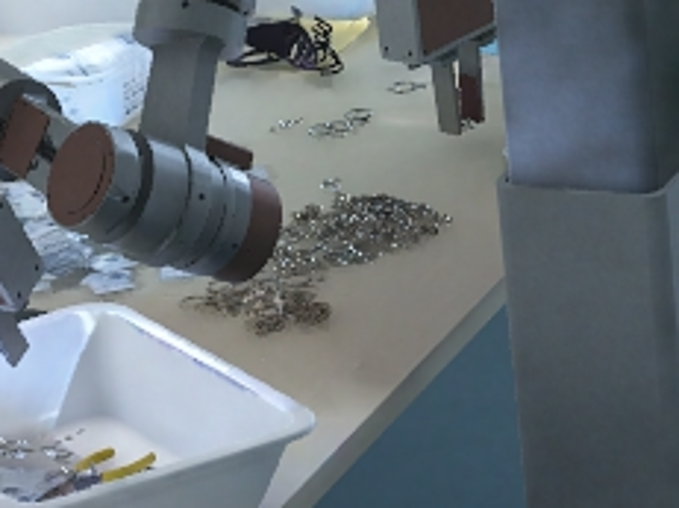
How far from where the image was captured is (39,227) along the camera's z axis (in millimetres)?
3810

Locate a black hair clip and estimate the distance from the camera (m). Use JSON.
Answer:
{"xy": [280, 45], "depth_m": 4.212}

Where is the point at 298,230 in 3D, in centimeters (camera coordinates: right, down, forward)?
(-3.6, -2.0, 384.2)

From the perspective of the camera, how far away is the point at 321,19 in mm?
4342

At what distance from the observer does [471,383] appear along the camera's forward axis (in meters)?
5.31

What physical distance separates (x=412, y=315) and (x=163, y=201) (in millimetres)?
792

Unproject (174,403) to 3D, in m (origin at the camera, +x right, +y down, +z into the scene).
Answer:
(-0.126, 0.115, 3.415)

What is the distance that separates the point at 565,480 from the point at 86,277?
487 millimetres

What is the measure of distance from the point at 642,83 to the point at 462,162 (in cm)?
57.3

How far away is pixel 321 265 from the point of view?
3.75 m

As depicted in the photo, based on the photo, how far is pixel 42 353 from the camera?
3.48 m

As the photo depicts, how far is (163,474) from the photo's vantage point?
3.20m

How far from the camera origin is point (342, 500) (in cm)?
504.1

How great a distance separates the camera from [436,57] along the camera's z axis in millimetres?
3916

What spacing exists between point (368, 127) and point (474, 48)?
0.494 feet
